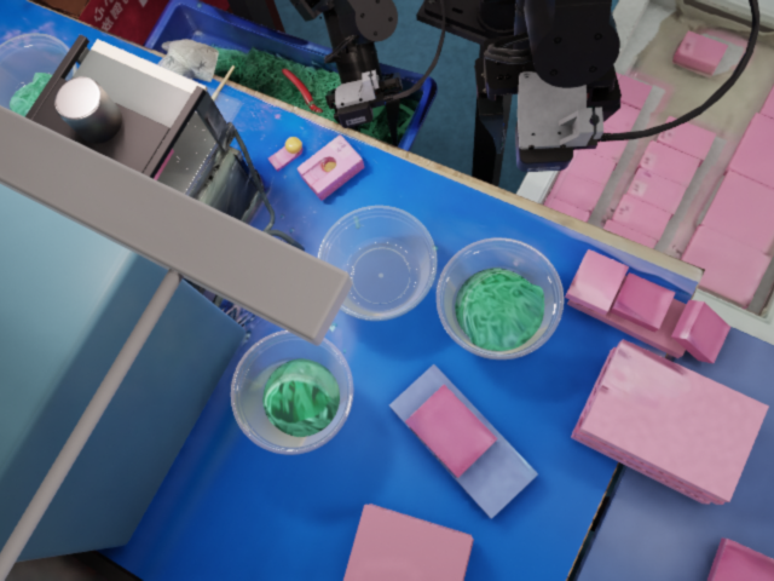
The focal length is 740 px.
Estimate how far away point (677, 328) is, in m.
0.800
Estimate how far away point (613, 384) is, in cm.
75.0
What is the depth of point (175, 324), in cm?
70.7
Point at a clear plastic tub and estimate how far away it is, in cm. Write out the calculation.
Pixel: (388, 291)
Edge pixels: (358, 209), (403, 314)
Size in pixels = sqrt((403 - 358)**2 + (314 - 209)**2) = 114 px
Actual size ~ 13.7 cm
Depth = focal length * actual size / size in pixels = 740 * 13.7 / 114 = 88.9 cm
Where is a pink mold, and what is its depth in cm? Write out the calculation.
Pixel: (342, 156)
Edge pixels: (308, 185), (354, 149)
Size in pixels = sqrt((354 - 308)**2 + (185 - 149)**2) = 58 px
Actual size ~ 7.2 cm
Depth = focal length * actual size / size in pixels = 740 * 7.2 / 58 = 91.9 cm
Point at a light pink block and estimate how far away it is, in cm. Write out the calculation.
Pixel: (698, 426)
Edge pixels: (653, 468), (696, 372)
Size in pixels = sqrt((696 - 653)**2 + (468 - 372)**2) = 105 px
Actual size ~ 10.6 cm
Depth = focal length * actual size / size in pixels = 740 * 10.6 / 105 = 74.7 cm
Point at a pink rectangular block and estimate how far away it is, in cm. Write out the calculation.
Pixel: (648, 300)
Edge pixels: (619, 291), (666, 313)
Size in pixels = sqrt((666 - 619)**2 + (313 - 291)**2) = 52 px
Actual size ~ 5.4 cm
Depth = focal length * actual size / size in pixels = 740 * 5.4 / 52 = 76.8 cm
